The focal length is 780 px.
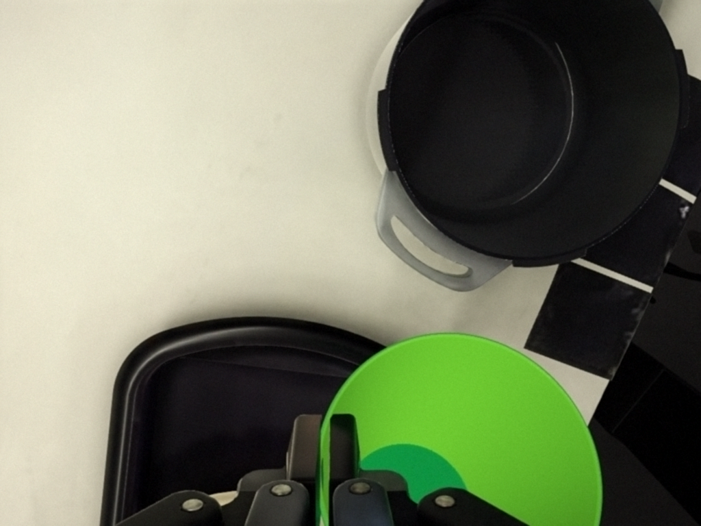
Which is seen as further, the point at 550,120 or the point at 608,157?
the point at 550,120

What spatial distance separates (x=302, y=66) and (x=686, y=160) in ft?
0.631

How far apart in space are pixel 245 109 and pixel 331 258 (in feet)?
0.268

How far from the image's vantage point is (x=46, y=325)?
0.375 metres

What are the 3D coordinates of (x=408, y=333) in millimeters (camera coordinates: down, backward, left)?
(35, -388, -29)

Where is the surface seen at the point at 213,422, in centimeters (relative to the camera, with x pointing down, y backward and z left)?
(8.0, -38.7, 6.8)

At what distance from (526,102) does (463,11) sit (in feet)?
0.169

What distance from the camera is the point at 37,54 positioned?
1.150 feet

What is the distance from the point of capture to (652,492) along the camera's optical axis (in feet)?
4.224

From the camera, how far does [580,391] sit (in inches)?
15.74

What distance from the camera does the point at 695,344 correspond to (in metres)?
1.242

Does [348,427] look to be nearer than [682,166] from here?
Yes

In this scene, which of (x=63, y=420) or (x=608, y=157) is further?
(x=63, y=420)

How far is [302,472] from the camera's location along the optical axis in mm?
181

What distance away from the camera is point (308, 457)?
0.616 ft

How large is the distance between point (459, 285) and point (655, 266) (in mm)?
144

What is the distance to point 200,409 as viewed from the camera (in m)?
0.385

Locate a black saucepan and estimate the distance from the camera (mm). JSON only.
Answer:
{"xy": [555, 135], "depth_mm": 372}
